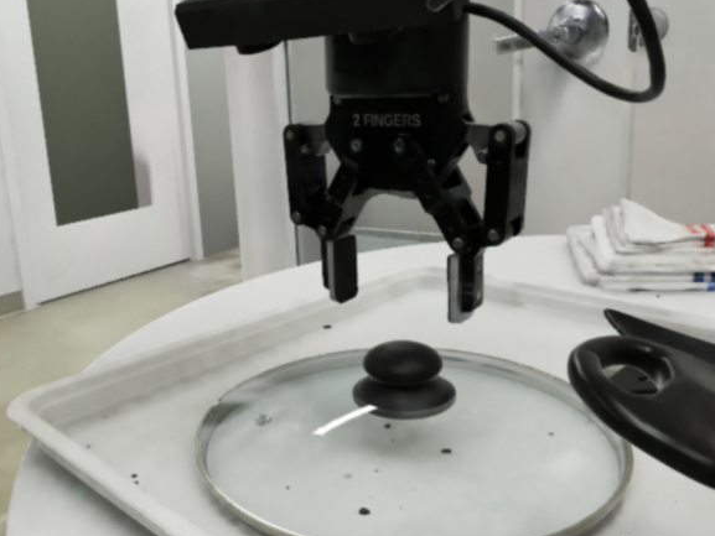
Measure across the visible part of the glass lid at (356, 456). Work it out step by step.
Actual size: about 23.4 cm
Endpoints: (194, 456), (632, 456)
Apparent size = 632 - 194 = 438 px
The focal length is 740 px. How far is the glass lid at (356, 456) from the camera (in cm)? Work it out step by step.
Distance = focal length * actual size / apparent size = 740 * 23.4 / 438 = 39.5 cm
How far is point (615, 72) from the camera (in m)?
1.05
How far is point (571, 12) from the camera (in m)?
1.06
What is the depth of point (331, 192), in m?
0.41
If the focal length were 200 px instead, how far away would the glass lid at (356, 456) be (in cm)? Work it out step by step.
Distance = focal length * actual size / apparent size = 200 * 23.4 / 438 = 10.7 cm
